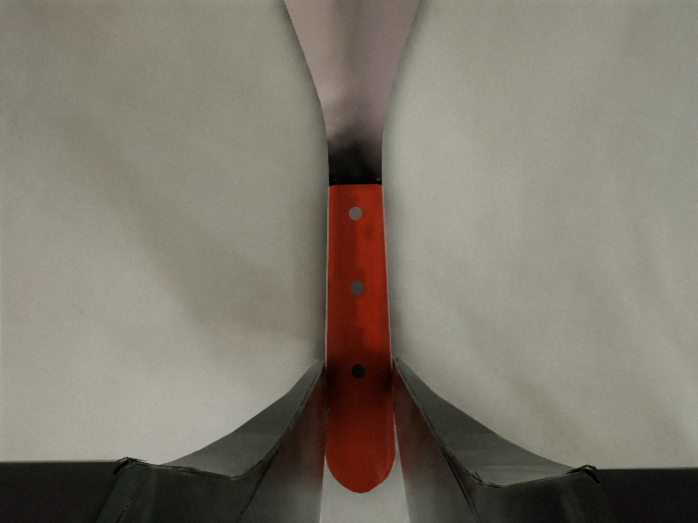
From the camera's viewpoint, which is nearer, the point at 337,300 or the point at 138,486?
the point at 138,486

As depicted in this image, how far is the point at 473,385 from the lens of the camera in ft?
0.507

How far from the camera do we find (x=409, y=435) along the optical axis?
103 millimetres

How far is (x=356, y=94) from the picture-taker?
0.512ft

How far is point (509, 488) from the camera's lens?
0.128 ft

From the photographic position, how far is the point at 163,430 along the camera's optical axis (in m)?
0.159

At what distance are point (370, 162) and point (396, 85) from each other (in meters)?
0.038

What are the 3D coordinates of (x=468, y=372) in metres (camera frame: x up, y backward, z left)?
(-0.045, -0.155, -0.048)

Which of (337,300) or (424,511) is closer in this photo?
(424,511)

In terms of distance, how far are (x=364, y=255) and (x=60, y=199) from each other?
0.136 m

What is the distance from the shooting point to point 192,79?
0.549 feet

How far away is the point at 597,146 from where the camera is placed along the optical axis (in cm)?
15.8

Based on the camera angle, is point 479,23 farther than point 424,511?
Yes

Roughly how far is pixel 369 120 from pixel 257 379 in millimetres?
116

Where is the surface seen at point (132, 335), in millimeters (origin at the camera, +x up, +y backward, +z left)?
(-31, -162, 92)

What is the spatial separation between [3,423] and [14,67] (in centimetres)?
15.6

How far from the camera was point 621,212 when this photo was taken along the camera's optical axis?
0.512 feet
